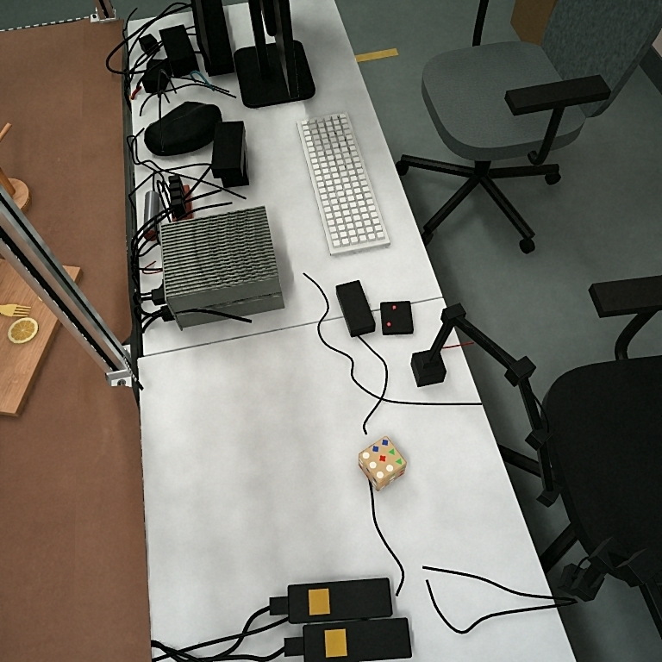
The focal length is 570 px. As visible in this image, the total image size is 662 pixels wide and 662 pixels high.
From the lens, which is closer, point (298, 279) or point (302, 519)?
point (302, 519)

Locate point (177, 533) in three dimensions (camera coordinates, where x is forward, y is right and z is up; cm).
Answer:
(94.3, -25.2, -33.4)

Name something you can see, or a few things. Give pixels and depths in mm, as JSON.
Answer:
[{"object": "long black box", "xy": [208, 17], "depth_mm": 1574}, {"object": "control box", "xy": [218, 269], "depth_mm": 1067}, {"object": "monitor", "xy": [288, 67], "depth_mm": 1192}, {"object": "black rectangular box", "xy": [357, 317], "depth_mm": 1102}, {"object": "keyboard", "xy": [326, 136], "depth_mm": 1366}, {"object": "lemon slice", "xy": [20, 335], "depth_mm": 1111}]

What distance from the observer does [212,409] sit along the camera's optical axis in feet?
3.44

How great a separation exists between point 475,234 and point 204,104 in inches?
45.43

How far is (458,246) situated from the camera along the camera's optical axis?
212.5cm

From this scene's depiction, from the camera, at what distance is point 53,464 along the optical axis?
3.292ft

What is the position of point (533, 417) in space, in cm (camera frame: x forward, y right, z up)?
(77.3, 27.4, -11.7)

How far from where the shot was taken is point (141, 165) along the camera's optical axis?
4.483 ft

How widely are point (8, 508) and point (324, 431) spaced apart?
1.803 feet

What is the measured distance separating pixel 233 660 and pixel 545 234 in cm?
181.1

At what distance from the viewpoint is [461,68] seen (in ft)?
6.20

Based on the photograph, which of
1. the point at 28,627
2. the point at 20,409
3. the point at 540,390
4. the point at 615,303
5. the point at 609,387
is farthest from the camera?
the point at 540,390

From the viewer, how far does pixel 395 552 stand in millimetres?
915

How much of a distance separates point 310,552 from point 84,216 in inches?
34.79

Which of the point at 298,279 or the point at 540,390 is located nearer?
the point at 298,279

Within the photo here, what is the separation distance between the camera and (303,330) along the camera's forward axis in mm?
1125

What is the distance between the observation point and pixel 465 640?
2.791 feet
